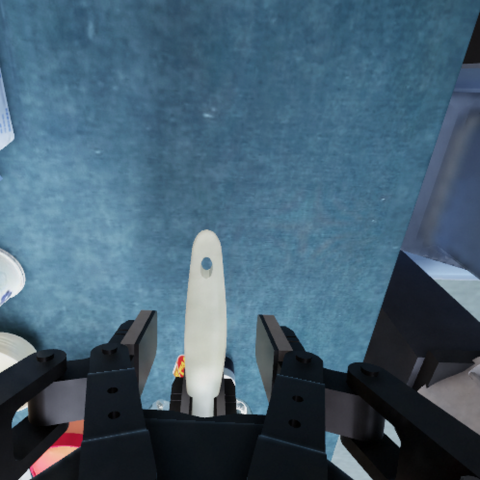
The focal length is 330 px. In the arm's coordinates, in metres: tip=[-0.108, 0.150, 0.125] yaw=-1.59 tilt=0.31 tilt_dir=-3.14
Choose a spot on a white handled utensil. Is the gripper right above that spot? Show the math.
White handled utensil: at (198, 326)
Going straight down, the gripper lands at: (207, 301)
Error right in the picture ~ -0.004 m
Error up in the picture ~ -0.015 m
Picture right, in the arm's axes = (cos(yaw), sin(yaw)) = (cos(-1.59), sin(-1.59)) = (-0.019, -1.000)
Picture up, in the arm's axes = (-sin(yaw), cos(yaw)) = (1.000, -0.019)
Move = error right * picture right + error up * picture up = -0.004 * (-0.019, -1.000) + (-0.015) * (1.000, -0.019) = (-0.015, 0.004) m
Goal = tip + move = (-0.108, 0.150) + (-0.015, 0.004) = (-0.123, 0.154) m
Distance to move = sqrt((-0.015)**2 + 0.004**2) = 0.016 m
Lined up (within 0.02 m)? 0.016 < 0.02, so yes
